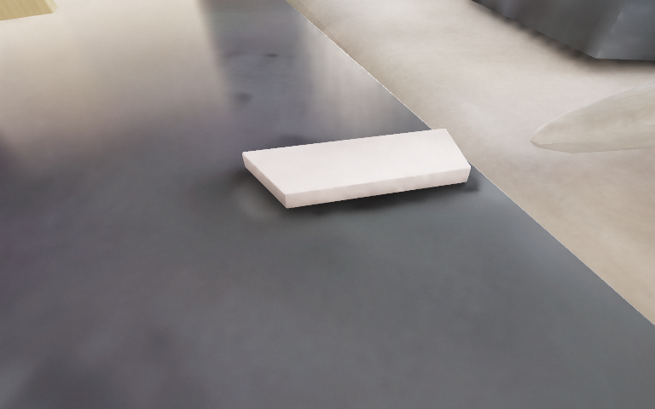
nearer to lens (the cream pillow at pixel [613, 122] / the spot at [140, 66]) = cream pillow at pixel [613, 122]
the spot at [118, 335] vs the spot at [198, 77] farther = spot at [198, 77]
depth excess of the spot at [124, 137] over the small flat block at pixel [400, 159] (m) = 0.034
the spot at [94, 111] / the small flat block at pixel [400, 159] distance (m) = 0.163
the spot at [356, 84] depth from viewpoint (m) = 0.197
the spot at [124, 137] ↔ the cream pillow at pixel [613, 122] distance (m) = 0.213
